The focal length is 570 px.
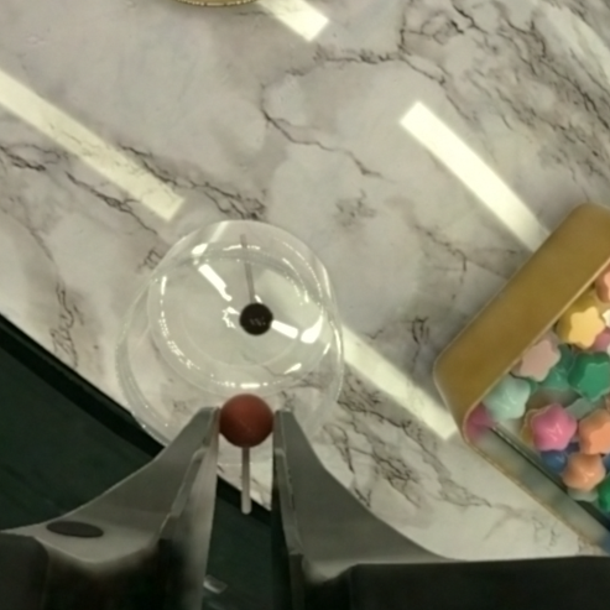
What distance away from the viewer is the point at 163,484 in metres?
0.090

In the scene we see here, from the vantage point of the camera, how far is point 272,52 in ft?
0.704

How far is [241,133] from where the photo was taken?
0.740ft

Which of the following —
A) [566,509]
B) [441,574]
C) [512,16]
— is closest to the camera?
[441,574]

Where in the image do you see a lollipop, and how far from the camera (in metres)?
[255, 423], 0.139 metres

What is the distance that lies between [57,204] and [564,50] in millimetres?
227

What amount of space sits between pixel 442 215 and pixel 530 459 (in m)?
0.138

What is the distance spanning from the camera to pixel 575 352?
0.808ft

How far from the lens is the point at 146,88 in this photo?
21.8 cm

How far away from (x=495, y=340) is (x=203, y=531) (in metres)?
0.153

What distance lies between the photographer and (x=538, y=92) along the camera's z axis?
22.0 centimetres

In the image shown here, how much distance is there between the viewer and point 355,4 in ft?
0.684

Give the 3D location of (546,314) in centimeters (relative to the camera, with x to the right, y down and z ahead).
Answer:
(9.1, 0.2, 20.4)

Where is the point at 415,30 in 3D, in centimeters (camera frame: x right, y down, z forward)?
(4.5, -11.2, 21.2)

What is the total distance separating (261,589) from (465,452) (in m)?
0.144

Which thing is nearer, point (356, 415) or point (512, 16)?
point (512, 16)

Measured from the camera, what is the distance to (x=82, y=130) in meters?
0.222

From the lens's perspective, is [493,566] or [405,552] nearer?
[493,566]
